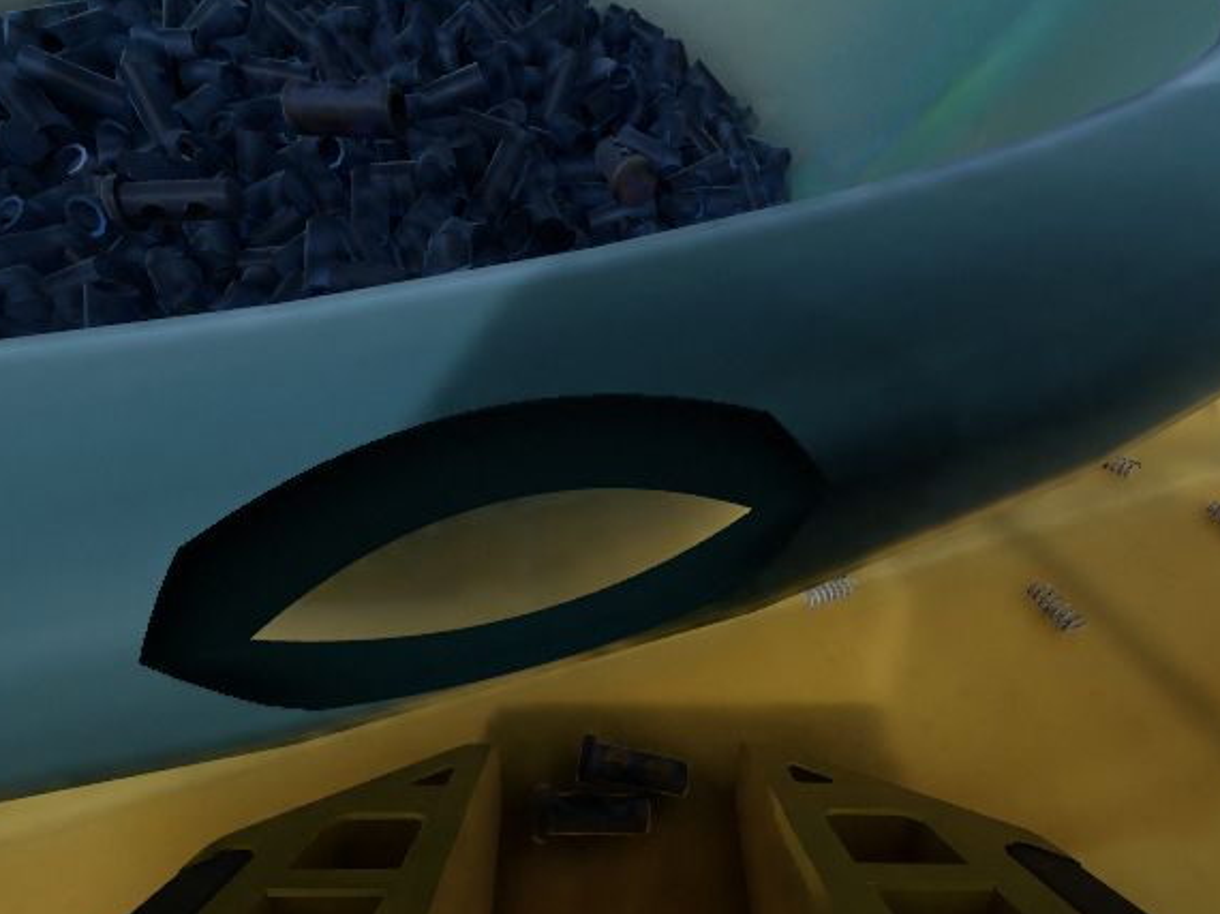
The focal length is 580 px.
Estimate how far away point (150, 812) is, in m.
0.089
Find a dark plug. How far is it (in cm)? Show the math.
Pixel: (634, 765)
Edges: (580, 757), (688, 775)
Size in the image = √((688 − 580)² + (775 − 757)²) = 109 px
True size ≈ 1.7 cm
Depth = focal length × true size / size in the image = 580 × 1.7 / 109 = 9.0 cm
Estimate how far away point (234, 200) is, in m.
0.080
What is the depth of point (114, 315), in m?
0.105
